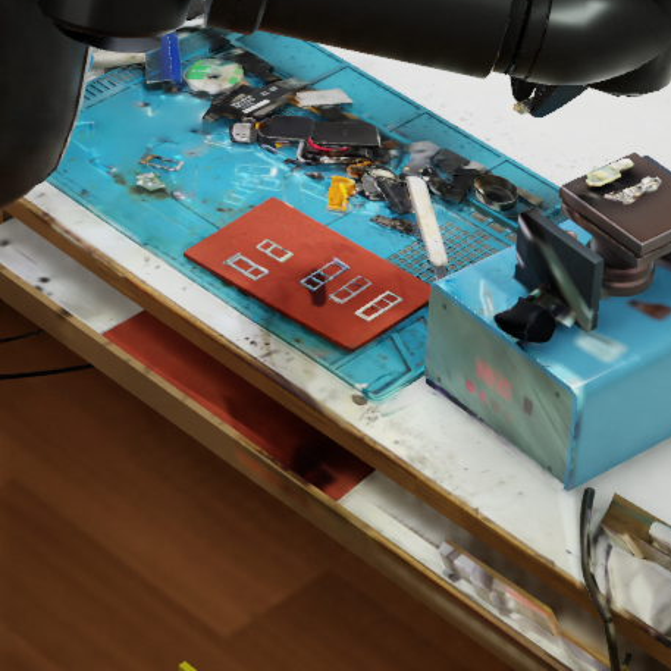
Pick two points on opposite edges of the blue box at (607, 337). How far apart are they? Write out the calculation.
Actual size ≈ 19.0 cm
Edge pixels: (543, 214), (662, 441)
Size in pixels = √((662 - 543)² + (441 - 214)²) = 256 px
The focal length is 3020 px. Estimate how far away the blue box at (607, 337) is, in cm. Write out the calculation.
Distance from the camera = focal length · actual size / size in pixels = 3020 · 19.0 / 256 = 224.1 cm
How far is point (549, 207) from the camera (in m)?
2.406
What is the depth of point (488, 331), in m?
2.137
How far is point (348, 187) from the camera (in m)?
2.406
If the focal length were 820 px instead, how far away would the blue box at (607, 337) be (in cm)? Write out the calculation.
Distance from the camera = focal length · actual size / size in pixels = 820 · 19.0 / 256 = 60.9 cm
